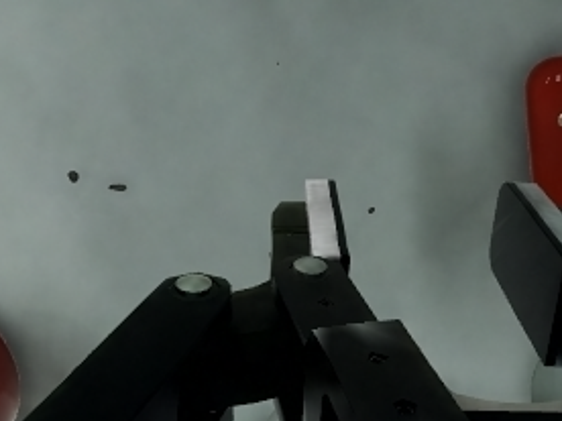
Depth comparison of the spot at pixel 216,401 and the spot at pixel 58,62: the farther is the spot at pixel 58,62.
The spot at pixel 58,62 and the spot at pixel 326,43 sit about 0.078 m from each other.
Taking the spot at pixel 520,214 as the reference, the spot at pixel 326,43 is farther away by 0.067 m.
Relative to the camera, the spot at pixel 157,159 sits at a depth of 0.234 m.
